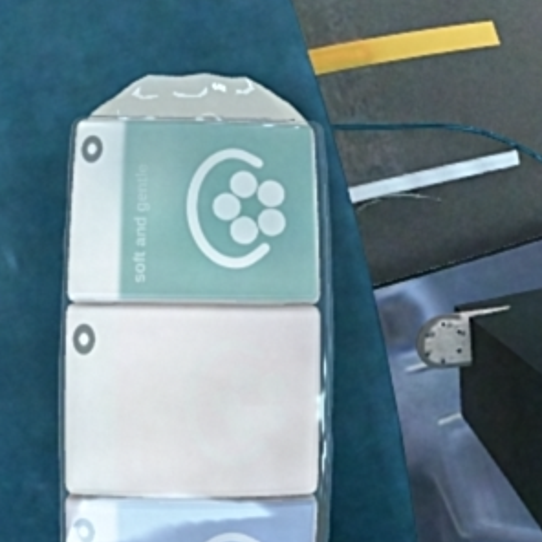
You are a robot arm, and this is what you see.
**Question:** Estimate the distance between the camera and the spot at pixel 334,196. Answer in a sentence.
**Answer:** I'd say 0.221 m.

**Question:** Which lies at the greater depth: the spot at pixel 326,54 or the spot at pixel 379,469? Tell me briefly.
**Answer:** Looks like the spot at pixel 326,54.

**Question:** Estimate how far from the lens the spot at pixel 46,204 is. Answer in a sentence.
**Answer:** It's about 0.221 m away.

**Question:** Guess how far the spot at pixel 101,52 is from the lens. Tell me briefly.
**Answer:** Looks like 0.210 m.

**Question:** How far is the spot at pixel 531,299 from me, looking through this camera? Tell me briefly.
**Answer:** Close to 0.586 m.

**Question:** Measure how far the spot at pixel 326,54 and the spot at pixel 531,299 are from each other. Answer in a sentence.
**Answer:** I'd say 0.556 m.

